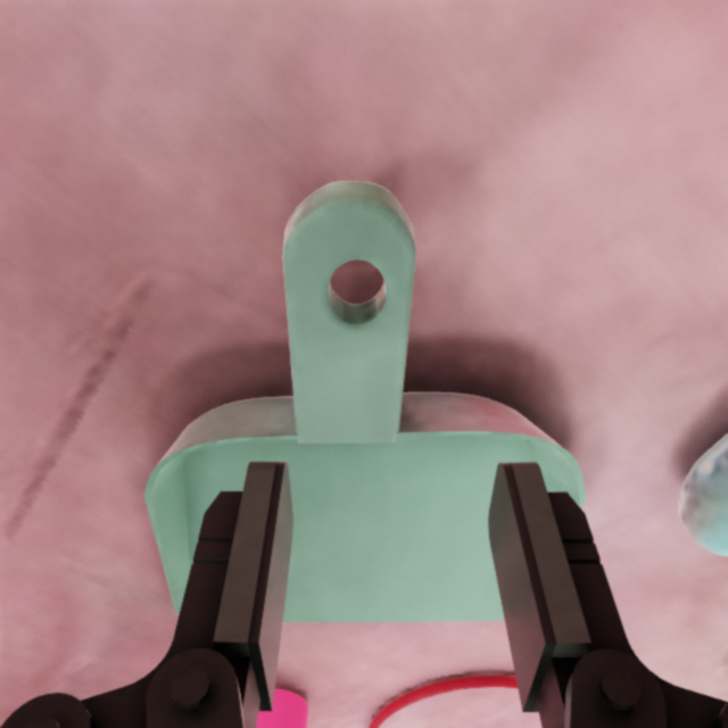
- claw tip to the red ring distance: 8.8 inches
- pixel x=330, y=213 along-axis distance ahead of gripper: 1.6 inches
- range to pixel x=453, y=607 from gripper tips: 6.7 inches
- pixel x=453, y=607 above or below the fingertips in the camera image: below
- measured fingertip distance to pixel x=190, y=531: 5.5 inches
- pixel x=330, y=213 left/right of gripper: left
